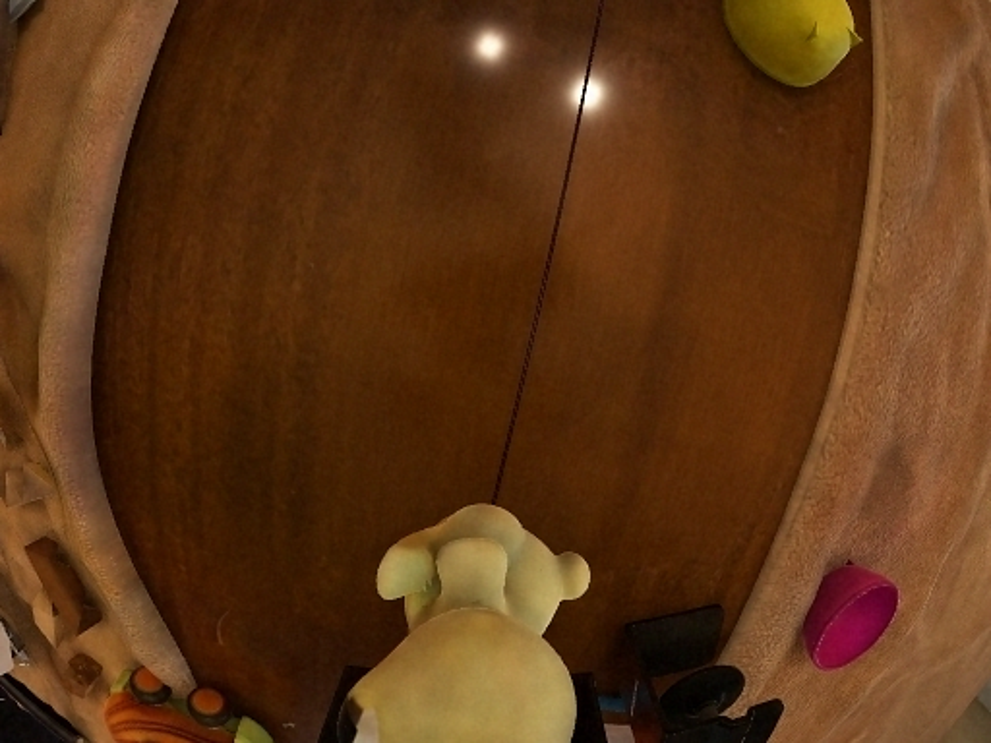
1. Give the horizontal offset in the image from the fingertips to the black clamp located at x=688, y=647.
4.2 inches right
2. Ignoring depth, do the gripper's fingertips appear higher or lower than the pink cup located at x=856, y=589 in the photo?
lower
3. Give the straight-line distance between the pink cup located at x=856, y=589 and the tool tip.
7.7 inches
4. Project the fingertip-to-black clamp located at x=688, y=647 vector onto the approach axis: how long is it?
3.6 inches
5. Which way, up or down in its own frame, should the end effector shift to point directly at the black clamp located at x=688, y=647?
down
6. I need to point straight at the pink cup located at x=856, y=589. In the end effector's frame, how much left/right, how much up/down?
7.1 inches right and 1.8 inches down
